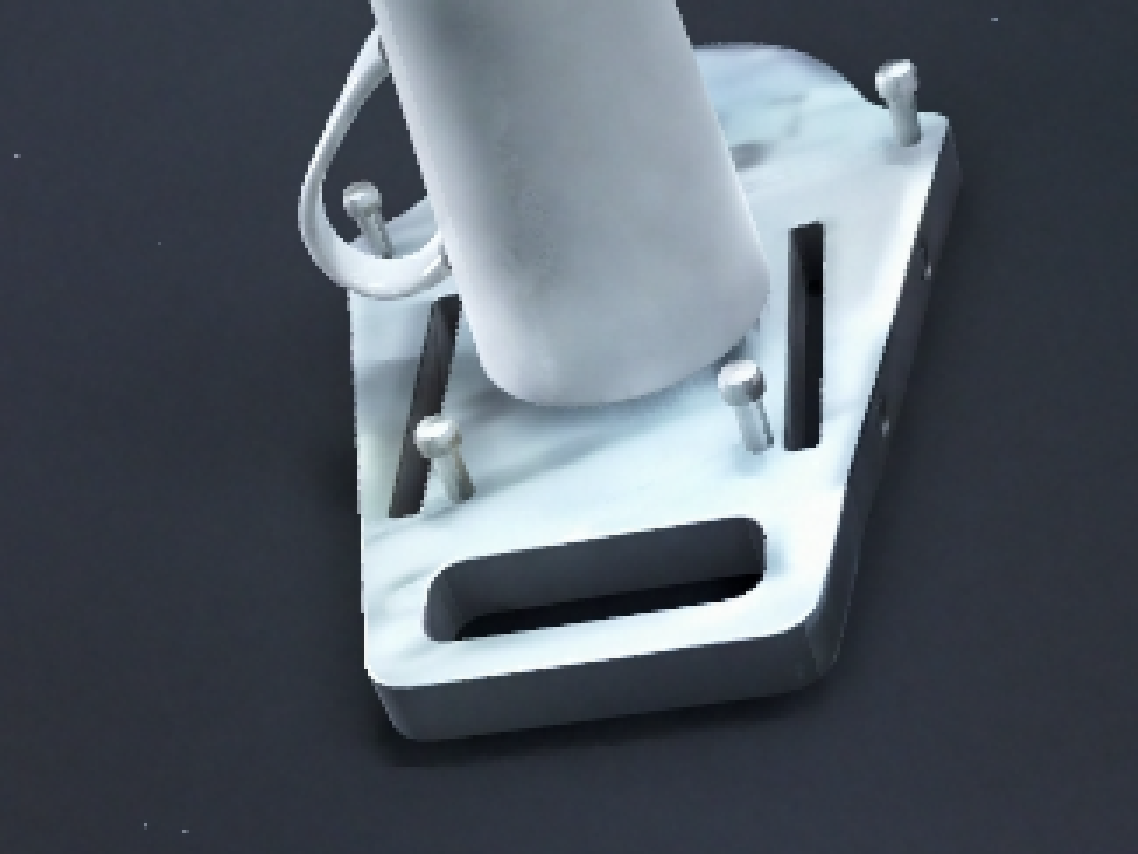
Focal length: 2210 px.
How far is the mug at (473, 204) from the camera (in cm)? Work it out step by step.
Real size ~ 12.2 cm
Edge pixels: (302, 204), (749, 204)
Size in pixels = 749 - 302 = 447 px
Depth = focal length * real size / size in pixels = 2210 * 12.2 / 447 = 60.3 cm
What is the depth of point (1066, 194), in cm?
63.2
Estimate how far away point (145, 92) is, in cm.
87.6
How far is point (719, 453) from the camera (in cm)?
56.7
